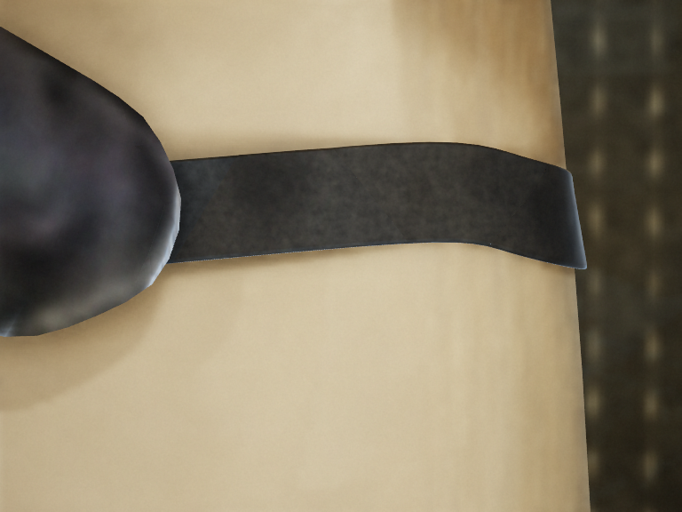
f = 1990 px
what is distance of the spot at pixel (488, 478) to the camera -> 43.0 cm.
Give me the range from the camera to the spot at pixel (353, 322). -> 43.0 cm.
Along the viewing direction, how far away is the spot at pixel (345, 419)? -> 42.7 cm.
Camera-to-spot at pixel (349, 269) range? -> 43.1 cm.
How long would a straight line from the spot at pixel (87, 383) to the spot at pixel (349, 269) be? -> 6.1 cm.
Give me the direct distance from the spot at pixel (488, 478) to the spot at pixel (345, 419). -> 3.4 cm.
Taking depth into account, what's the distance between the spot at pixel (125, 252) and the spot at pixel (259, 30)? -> 6.7 cm.
